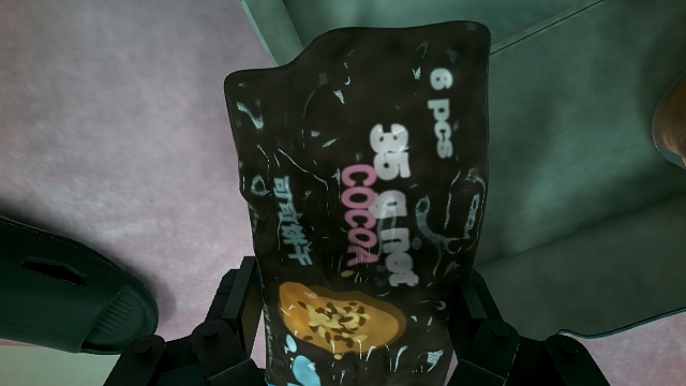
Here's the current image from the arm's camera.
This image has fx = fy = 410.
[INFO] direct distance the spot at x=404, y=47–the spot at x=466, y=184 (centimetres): 5
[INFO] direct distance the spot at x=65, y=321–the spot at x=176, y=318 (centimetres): 9
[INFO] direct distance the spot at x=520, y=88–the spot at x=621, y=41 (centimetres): 7
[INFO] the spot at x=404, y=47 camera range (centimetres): 12
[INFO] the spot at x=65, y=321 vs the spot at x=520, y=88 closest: spot at x=520, y=88
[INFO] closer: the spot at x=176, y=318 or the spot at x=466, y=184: spot at x=466, y=184
